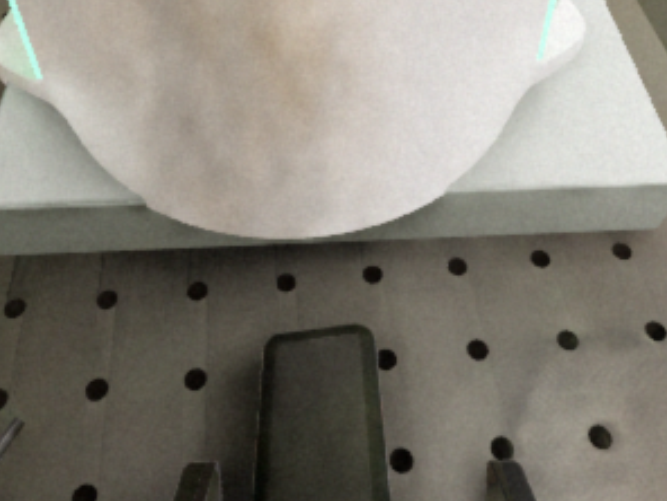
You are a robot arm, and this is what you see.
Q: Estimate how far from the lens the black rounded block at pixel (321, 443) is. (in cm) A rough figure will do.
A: Approximately 16 centimetres.
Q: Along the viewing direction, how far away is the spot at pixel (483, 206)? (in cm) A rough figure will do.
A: Looks like 19 centimetres.
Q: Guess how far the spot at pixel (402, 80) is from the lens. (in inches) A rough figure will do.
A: About 6 inches.
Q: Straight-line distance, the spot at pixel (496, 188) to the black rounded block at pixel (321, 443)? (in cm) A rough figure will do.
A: I get 8 centimetres.
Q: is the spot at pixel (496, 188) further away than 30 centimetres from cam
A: No
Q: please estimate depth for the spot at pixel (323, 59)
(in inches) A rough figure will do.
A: Somewhere near 5 inches.
